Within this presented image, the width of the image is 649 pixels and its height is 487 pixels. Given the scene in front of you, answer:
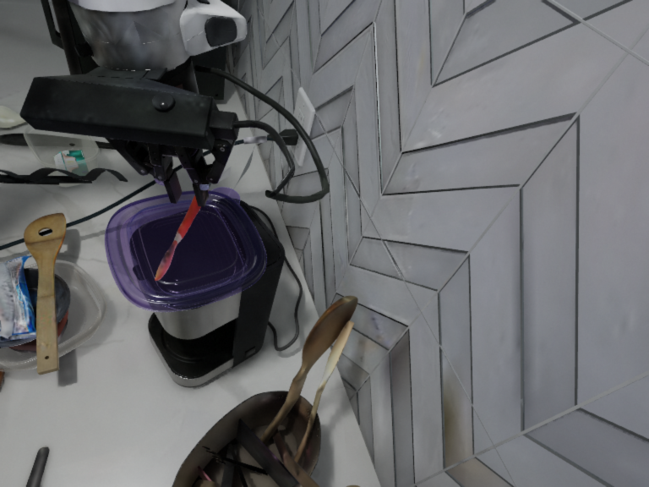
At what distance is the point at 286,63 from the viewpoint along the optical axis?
78.8cm

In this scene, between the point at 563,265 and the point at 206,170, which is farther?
the point at 206,170

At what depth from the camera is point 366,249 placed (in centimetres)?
56.0

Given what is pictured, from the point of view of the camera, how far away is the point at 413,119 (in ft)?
1.400

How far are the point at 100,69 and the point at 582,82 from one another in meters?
0.360

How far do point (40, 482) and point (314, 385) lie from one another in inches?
15.40

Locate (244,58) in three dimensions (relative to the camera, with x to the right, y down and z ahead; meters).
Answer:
(-0.224, -0.518, 1.094)

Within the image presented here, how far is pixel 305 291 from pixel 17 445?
0.490 meters

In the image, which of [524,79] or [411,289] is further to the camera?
[411,289]

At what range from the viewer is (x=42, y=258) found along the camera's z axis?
622mm

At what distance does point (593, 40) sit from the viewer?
0.250 meters

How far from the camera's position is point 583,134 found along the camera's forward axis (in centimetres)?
26.2

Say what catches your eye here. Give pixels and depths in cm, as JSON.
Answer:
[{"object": "dark grey utensil", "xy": [35, 478], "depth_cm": 49.8}, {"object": "power cord", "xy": [95, 215], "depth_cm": 70.2}, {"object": "light wooden spoon", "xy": [48, 247], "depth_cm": 63.8}, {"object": "red utensil", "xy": [169, 255], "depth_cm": 42.8}]

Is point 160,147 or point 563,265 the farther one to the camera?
point 160,147

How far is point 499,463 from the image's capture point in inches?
14.30

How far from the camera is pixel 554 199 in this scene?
288 mm

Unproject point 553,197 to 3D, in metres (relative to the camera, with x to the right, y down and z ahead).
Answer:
(0.170, -0.034, 0.289)

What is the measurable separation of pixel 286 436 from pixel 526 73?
1.791ft
